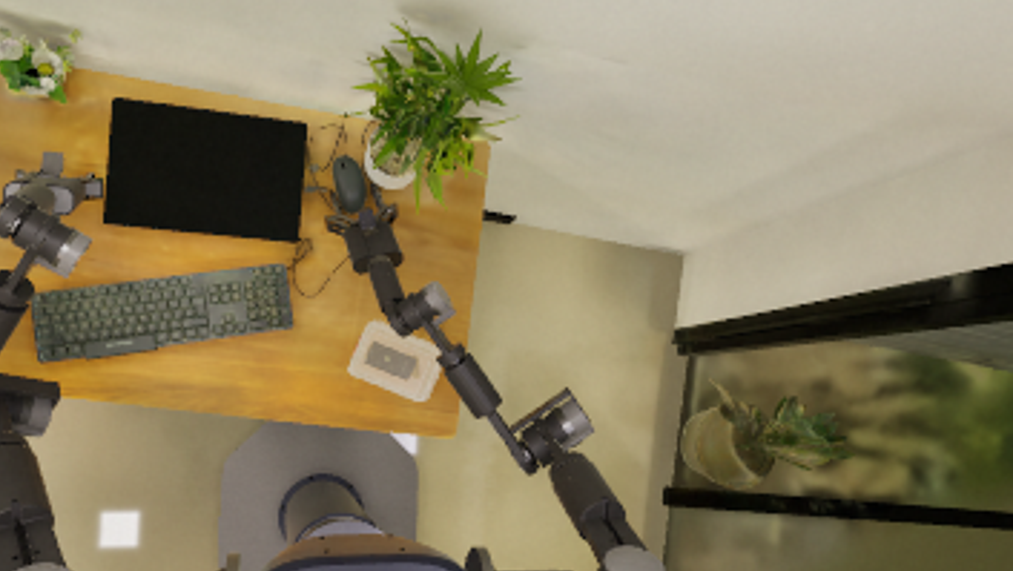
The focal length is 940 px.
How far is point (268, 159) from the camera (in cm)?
173.9
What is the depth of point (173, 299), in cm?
170.0
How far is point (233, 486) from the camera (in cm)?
235.7
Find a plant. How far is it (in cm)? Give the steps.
Position in the image: (715, 449)
Endpoints: (683, 427), (843, 459)
Size in pixels = sqrt((843 - 683)^2 + (459 - 427)^2) = 163 px
True size: about 46.0 cm
Distance = focal length * true size / size in pixels = 940 * 46.0 / 163 = 265.3 cm
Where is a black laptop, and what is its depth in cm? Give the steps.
Position in the image: (202, 147)
Endpoints: (199, 232), (211, 109)
Size in pixels = sqrt((211 - 199)^2 + (232 - 109)^2) = 124 px
True size: about 22.4 cm
Distance = focal length * true size / size in pixels = 940 * 22.4 / 124 = 169.8 cm
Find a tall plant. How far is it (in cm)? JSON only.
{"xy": [414, 113], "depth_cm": 153.3}
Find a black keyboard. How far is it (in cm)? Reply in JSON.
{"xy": [233, 302], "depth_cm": 172.9}
